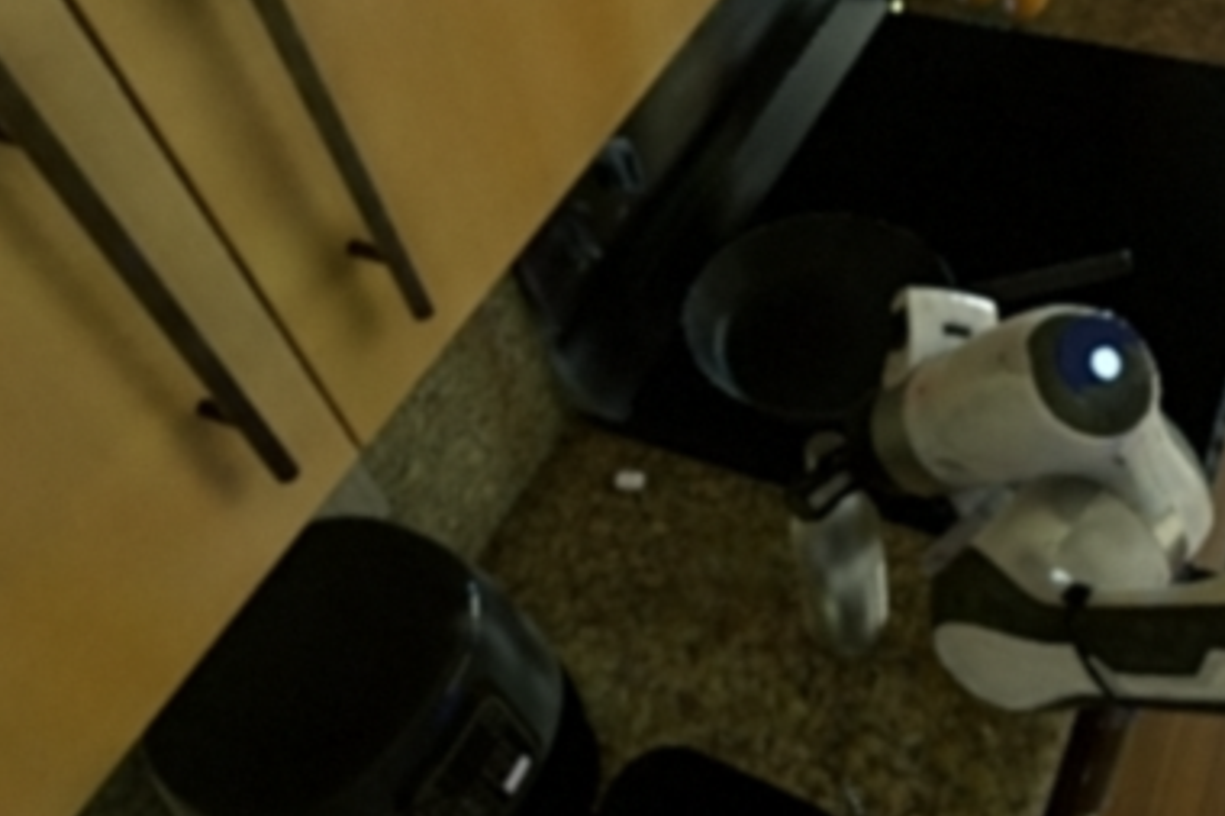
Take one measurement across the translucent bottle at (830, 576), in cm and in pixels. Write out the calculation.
Actual size ~ 7.3 cm
Edges: (799, 582), (883, 568)
Size in pixels = sqrt((883 - 799)**2 + (582 - 568)**2) = 85 px
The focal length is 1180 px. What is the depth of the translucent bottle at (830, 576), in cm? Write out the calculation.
Depth = focal length * actual size / size in pixels = 1180 * 7.3 / 85 = 101.3 cm
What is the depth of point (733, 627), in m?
1.129
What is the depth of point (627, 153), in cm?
113.6
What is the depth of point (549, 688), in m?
0.889
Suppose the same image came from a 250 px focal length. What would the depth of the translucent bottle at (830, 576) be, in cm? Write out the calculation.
Depth = focal length * actual size / size in pixels = 250 * 7.3 / 85 = 21.5 cm
